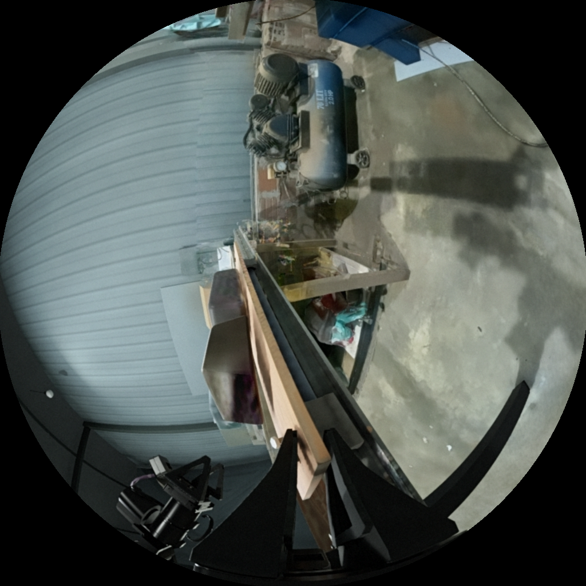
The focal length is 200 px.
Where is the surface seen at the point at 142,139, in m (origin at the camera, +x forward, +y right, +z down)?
(0.887, -1.104, -1.124)

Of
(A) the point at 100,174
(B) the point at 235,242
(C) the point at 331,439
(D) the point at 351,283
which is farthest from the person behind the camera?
(A) the point at 100,174

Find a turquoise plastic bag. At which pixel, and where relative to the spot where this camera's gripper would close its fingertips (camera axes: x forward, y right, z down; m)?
(350, 315), offset (0.918, 0.285, 0.040)

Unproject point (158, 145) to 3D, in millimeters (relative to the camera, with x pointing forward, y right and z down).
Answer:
(962, -973, -1068)

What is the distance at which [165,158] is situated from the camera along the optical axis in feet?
3.393

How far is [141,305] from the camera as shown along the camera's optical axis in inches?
55.19

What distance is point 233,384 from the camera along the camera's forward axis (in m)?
0.141

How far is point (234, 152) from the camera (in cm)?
119.1

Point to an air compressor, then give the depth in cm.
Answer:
(321, 98), 76.0 cm

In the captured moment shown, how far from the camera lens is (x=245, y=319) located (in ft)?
0.670

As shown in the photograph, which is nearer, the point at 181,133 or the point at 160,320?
the point at 181,133

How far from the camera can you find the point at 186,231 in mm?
1321

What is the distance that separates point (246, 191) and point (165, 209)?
0.629 metres

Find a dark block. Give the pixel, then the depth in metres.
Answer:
(237, 387), 0.142 metres

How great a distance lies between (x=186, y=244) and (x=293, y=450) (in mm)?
1581

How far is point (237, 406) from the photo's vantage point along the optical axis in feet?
0.508

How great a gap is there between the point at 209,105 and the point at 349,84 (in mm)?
990

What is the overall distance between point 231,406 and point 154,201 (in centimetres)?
157.2

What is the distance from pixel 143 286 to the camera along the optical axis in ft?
4.431

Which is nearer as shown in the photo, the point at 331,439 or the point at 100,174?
the point at 331,439
